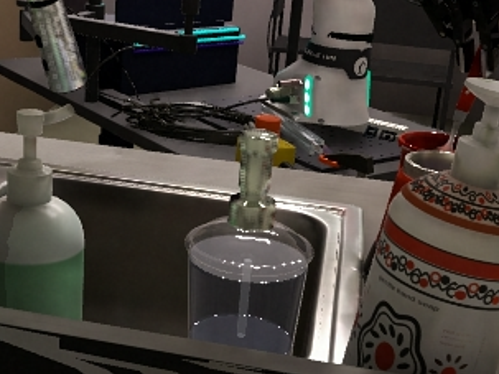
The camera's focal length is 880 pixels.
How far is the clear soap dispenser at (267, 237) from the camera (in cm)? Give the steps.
Real size: about 7.8 cm
Opposite edges: (197, 226), (311, 245)
Size in the image = sqrt((311 - 197)^2 + (245 - 226)^2) = 116 px
Depth = focal length * real size / size in the image = 880 * 7.8 / 116 = 59.2 cm
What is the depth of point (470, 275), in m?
0.486
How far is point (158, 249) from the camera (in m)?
1.050
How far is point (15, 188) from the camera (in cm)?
60.8
